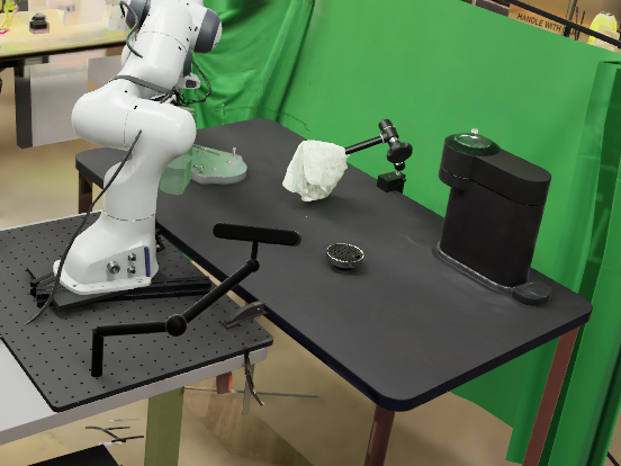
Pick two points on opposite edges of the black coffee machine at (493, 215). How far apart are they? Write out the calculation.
Actual span ≈ 34.8 cm
Edge pixels: (493, 142), (493, 288)
Span in pixels = 288 - 142 = 146 px
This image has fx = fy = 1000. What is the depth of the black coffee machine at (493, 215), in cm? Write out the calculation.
Distance from the camera = focal length * actual span / span in pixels = 1000 * 34.8 / 146 = 238.4 cm
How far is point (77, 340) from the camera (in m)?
1.947
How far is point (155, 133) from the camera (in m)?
1.985
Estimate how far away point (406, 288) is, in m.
2.320
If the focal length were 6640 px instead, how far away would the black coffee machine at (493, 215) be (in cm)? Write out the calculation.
Distance from the camera = focal length * actual span / span in pixels = 6640 * 34.8 / 146 = 1582.7 cm
